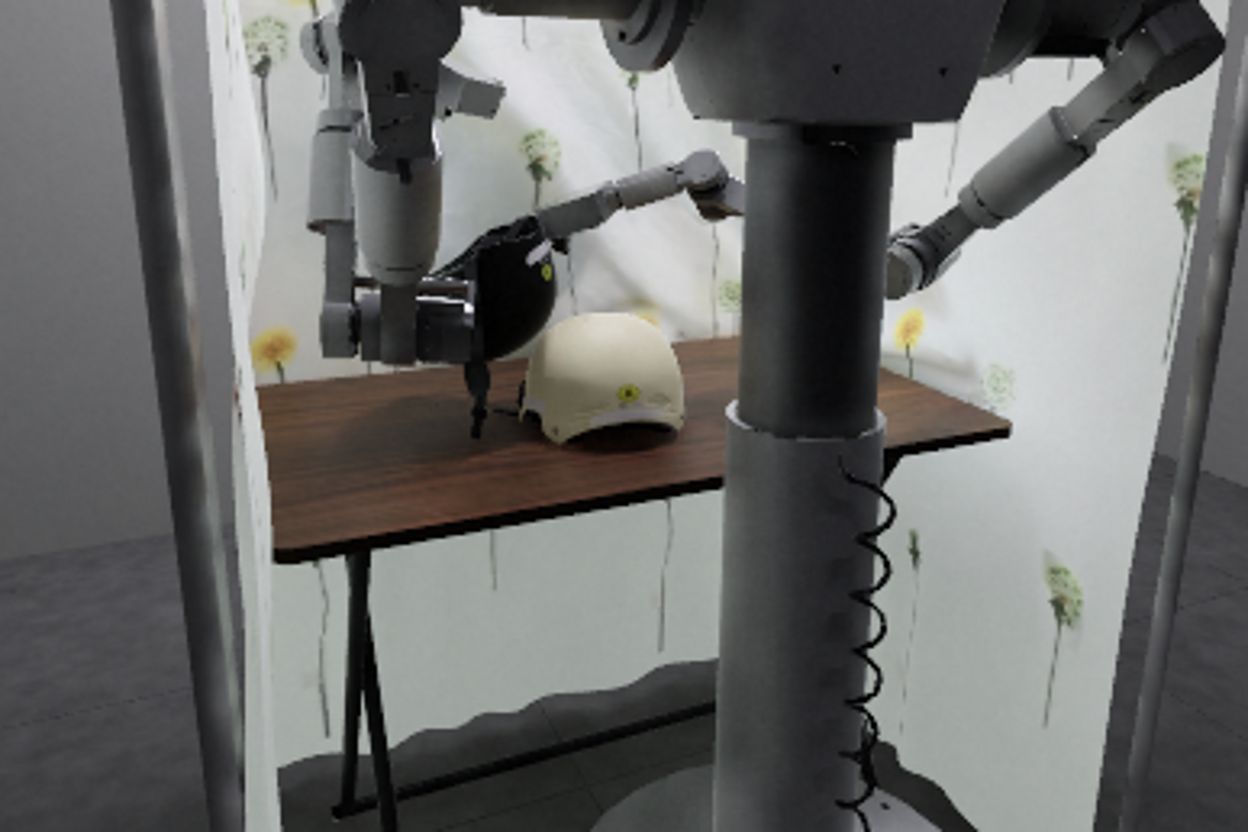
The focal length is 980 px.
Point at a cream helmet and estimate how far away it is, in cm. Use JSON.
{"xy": [585, 388], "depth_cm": 125.9}
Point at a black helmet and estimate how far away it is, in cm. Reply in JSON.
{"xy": [507, 307], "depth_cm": 125.6}
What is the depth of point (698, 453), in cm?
126.4
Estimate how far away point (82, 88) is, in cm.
234.5
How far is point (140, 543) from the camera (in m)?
2.615
